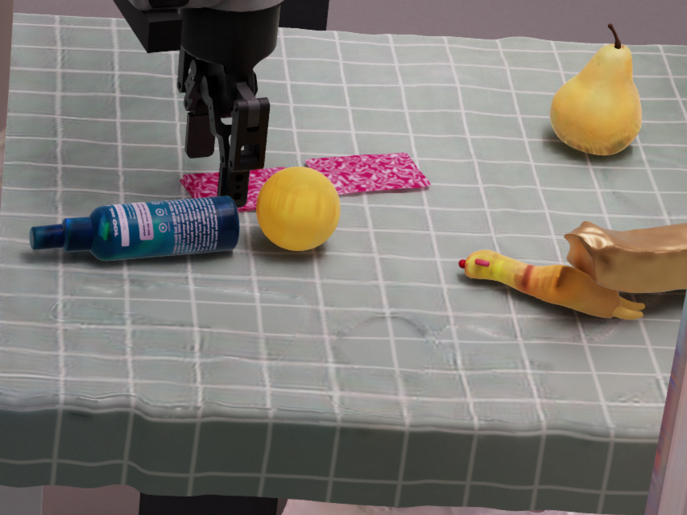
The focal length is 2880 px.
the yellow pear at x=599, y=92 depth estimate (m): 2.30
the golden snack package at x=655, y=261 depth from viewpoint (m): 2.09
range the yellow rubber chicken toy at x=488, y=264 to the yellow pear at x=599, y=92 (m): 0.24
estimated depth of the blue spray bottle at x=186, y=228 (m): 2.11
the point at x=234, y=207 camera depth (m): 2.13
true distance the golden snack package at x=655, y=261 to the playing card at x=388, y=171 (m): 0.27
